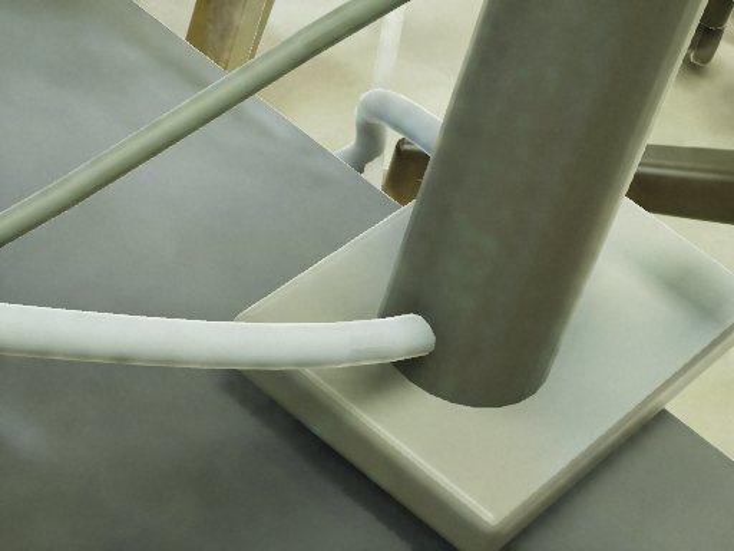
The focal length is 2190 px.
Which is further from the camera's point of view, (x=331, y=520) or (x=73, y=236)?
(x=73, y=236)

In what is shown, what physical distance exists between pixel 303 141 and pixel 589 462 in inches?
3.92

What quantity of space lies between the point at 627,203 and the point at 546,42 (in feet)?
0.35

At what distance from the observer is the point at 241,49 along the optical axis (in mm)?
1338

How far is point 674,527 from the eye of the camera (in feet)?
1.28

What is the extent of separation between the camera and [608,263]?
0.41 m

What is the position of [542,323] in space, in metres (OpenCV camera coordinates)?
(0.029, 0.008, 0.362)

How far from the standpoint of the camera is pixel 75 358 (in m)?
0.31

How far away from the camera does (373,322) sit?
0.36m

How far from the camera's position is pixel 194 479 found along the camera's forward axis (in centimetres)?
37.1

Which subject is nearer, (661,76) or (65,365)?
(661,76)

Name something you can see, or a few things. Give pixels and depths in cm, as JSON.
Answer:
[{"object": "cable", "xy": [172, 131], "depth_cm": 32.3}]

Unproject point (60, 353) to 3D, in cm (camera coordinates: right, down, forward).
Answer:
(-4.3, 1.1, 30.7)

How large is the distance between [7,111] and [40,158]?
0.01 m

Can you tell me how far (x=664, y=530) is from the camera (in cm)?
38.9

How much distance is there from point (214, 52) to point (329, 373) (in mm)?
968

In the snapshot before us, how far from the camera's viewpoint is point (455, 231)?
0.35m

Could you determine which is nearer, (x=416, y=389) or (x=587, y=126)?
(x=587, y=126)
